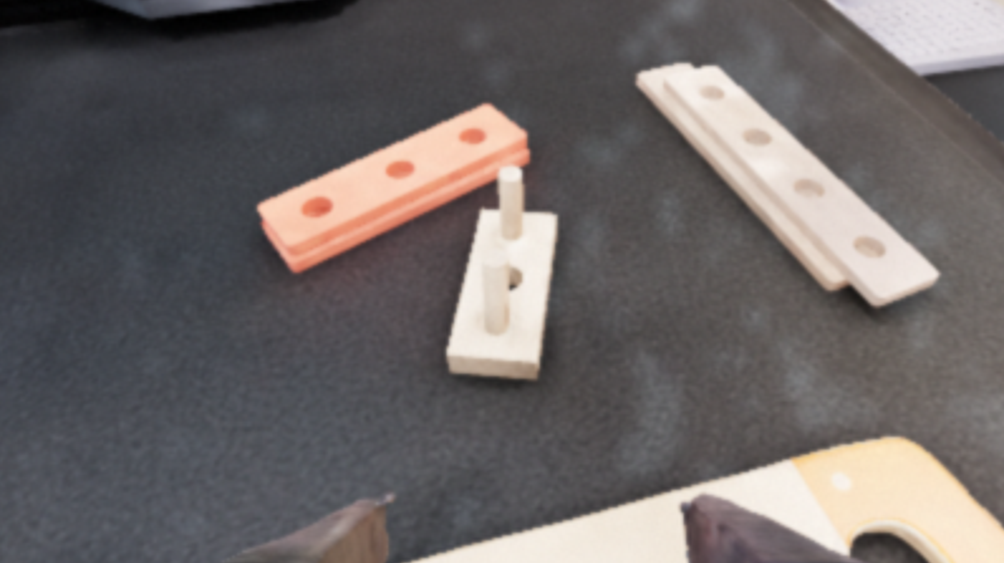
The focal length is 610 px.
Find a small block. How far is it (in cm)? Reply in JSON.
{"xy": [515, 342], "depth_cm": 19.5}
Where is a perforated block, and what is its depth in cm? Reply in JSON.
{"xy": [364, 180], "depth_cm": 24.0}
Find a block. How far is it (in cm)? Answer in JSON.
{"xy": [447, 195], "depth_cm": 24.7}
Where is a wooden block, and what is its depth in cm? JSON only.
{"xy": [884, 284], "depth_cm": 21.1}
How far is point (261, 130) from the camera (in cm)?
27.8
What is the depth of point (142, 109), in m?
0.287
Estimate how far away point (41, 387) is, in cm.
19.6
